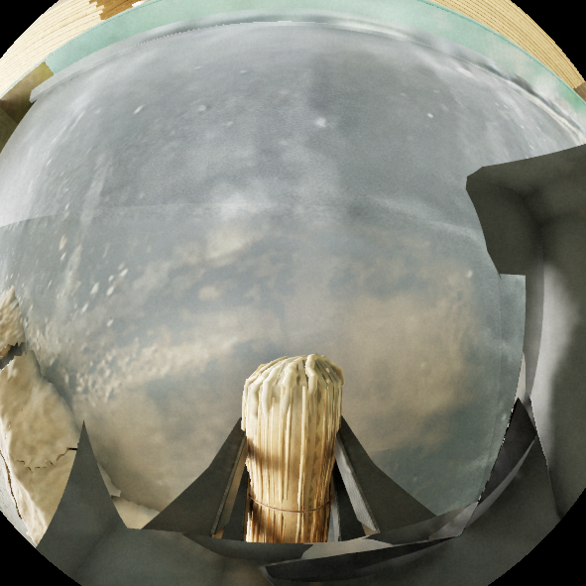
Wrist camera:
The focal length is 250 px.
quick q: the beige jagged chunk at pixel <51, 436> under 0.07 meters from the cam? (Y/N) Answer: N
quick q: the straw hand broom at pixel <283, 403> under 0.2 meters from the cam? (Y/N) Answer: Y
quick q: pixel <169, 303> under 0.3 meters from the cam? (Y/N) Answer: Y
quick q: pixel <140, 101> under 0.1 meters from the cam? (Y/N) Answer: N
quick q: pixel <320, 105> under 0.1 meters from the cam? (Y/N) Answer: N
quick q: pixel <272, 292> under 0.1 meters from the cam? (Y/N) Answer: N
